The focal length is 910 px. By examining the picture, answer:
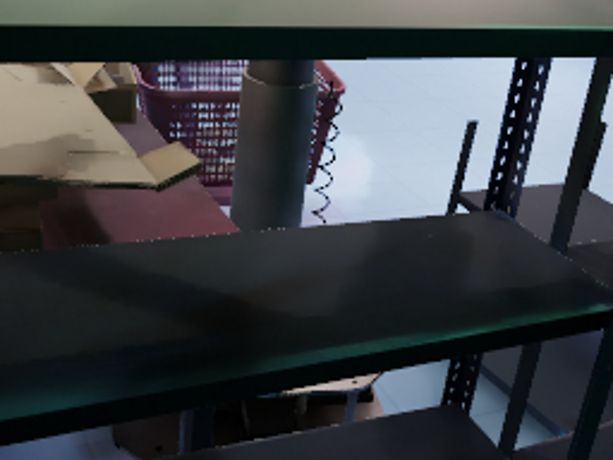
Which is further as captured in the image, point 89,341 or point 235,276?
point 235,276

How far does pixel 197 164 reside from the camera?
4.374 ft

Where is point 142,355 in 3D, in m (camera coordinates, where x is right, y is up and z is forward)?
(-0.172, -0.132, 0.980)

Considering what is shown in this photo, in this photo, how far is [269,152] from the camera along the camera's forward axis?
1.841 metres

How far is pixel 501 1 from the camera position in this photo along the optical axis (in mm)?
1025

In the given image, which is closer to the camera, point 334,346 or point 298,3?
point 298,3

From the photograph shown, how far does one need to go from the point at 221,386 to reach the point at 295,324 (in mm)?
141

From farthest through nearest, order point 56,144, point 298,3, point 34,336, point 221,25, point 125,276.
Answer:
point 56,144 → point 125,276 → point 34,336 → point 298,3 → point 221,25

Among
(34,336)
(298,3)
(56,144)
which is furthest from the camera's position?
(56,144)

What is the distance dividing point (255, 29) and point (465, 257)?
1.925 feet

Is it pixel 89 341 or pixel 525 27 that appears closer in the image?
pixel 525 27

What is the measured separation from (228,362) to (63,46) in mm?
399

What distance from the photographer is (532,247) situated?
1.317 m

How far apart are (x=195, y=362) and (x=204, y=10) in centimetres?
37.4

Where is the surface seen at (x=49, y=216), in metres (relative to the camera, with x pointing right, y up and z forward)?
(-0.437, 0.023, 1.582)

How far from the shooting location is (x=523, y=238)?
1.343 metres

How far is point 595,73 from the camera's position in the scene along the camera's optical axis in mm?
1219

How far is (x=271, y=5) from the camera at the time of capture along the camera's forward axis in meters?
0.864

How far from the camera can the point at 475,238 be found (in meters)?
1.325

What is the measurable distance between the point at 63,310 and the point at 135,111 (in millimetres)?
1022

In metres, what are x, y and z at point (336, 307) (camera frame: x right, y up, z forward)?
(0.037, -0.094, 1.108)

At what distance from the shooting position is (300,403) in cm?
212.0

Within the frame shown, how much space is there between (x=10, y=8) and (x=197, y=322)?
42.9 centimetres
